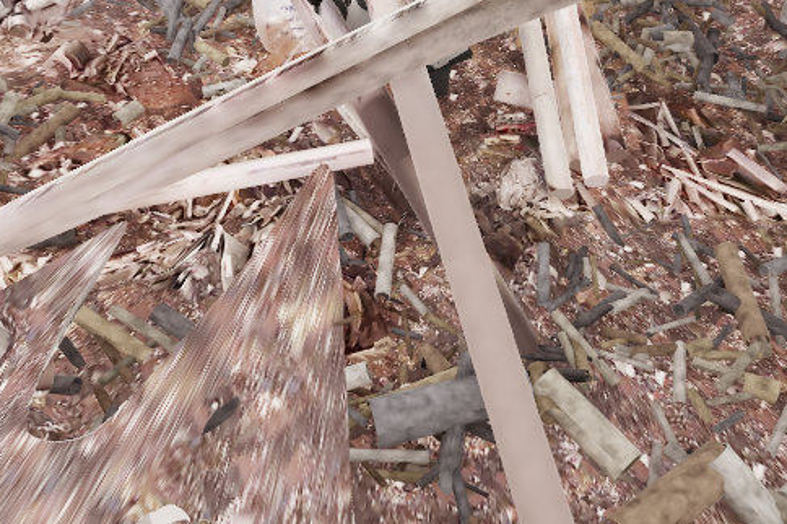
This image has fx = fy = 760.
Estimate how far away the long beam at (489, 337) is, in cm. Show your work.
Physical size ≈ 10.7 cm
Edge pixels: (467, 344), (512, 330)
Apparent size = sqrt((512 - 467)^2 + (344 - 330)^2) = 47 px
Depth = focal length * physical size / apparent size = 760 * 10.7 / 47 = 173.0 cm
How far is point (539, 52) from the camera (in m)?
2.47
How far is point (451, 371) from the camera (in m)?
1.86
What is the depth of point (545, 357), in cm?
191.9
